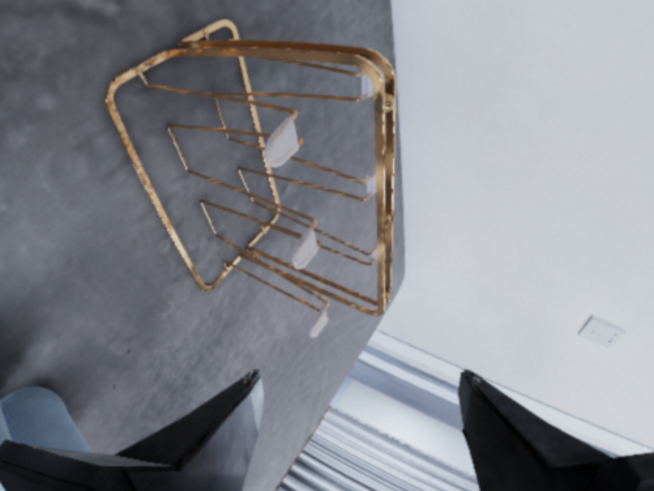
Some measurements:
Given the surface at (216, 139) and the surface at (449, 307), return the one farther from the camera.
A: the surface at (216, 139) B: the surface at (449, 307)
B
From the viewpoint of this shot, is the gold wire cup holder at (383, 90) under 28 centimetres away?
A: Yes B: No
A
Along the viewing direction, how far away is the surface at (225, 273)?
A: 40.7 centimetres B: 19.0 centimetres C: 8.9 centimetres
A
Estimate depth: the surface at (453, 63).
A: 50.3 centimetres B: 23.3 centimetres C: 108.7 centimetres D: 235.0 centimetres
A
